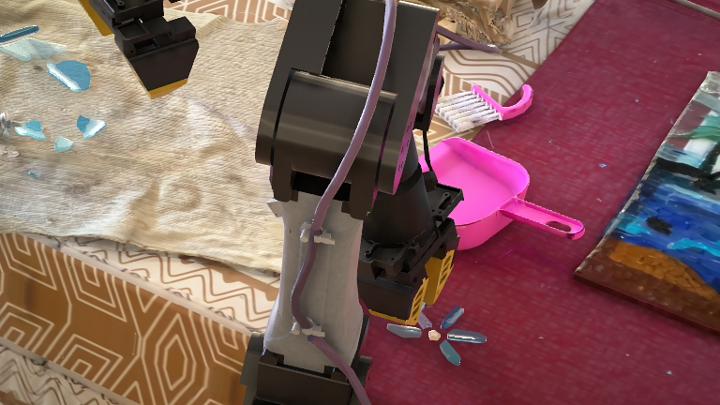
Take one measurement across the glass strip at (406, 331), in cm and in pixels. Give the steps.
Real size ≈ 2.7 cm
Edges: (387, 329), (420, 333)
Size in the image = sqrt((420 - 387)^2 + (333 - 329)^2) = 33 px
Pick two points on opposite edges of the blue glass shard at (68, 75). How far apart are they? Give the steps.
Real size ≈ 3.6 cm
Edges: (50, 75), (90, 75)
Size in the image = 90 - 50 = 40 px
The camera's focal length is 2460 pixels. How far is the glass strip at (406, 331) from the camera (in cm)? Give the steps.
Distance = focal length * real size / size in the image = 2460 * 2.7 / 33 = 201.3 cm
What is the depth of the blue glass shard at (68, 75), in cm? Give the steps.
Distance = focal length * real size / size in the image = 2460 * 3.6 / 40 = 221.4 cm
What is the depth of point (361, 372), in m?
1.75
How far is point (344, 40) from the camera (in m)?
1.59
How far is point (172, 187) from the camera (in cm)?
210.8
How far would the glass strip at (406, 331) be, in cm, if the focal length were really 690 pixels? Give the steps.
Distance = focal length * real size / size in the image = 690 * 2.7 / 33 = 56.5 cm
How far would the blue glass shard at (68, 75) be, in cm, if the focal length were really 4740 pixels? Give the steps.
Distance = focal length * real size / size in the image = 4740 * 3.6 / 40 = 426.6 cm
